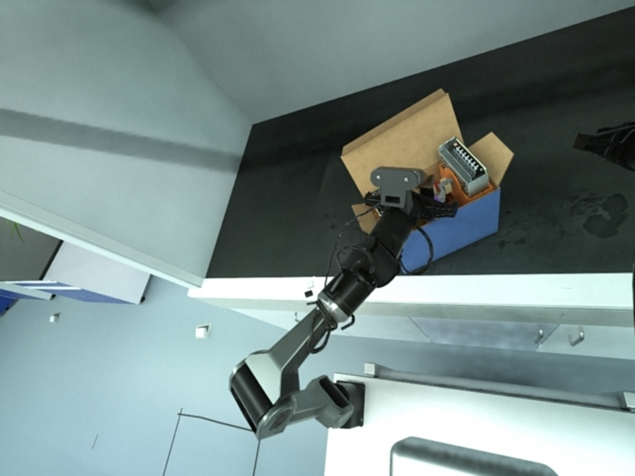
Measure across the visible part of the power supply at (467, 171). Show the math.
Actual span ≈ 12.0 cm
Endpoints: (444, 143), (484, 190)
Span in the image = sqrt((484 - 444)^2 + (190 - 143)^2) = 62 px
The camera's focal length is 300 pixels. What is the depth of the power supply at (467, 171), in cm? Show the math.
Depth = focal length * actual span / span in the image = 300 * 12.0 / 62 = 58.1 cm
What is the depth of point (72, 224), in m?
0.734
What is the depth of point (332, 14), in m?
0.919
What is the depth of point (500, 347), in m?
1.170
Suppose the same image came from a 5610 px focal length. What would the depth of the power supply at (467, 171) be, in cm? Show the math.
Depth = focal length * actual span / span in the image = 5610 * 12.0 / 62 = 1085.8 cm
